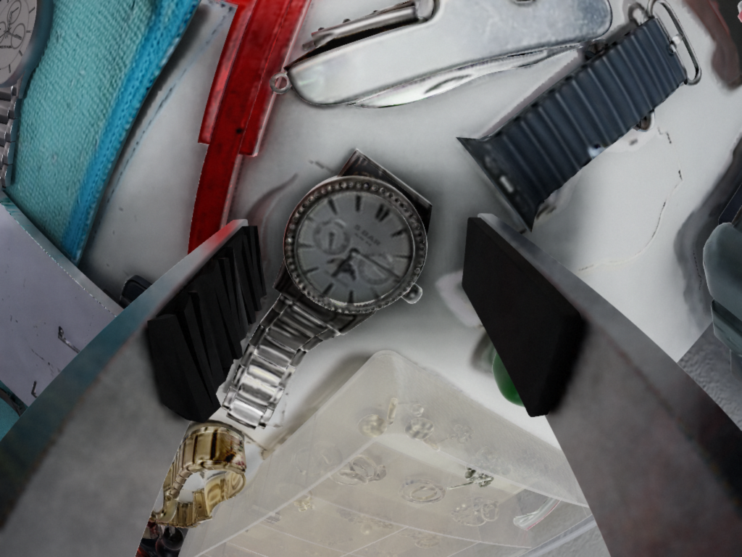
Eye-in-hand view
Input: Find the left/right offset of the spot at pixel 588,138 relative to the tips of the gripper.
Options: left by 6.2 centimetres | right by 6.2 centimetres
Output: right by 6.2 centimetres
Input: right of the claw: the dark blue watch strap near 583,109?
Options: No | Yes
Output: Yes
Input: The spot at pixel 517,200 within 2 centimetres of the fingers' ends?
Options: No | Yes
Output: No
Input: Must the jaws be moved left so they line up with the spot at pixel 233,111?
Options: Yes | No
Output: Yes
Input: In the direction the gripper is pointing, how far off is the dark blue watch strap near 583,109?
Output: 0.5 centimetres
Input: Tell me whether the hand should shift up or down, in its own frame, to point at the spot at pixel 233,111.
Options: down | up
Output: up
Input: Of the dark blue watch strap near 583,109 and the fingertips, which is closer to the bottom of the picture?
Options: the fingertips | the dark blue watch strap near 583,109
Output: the fingertips
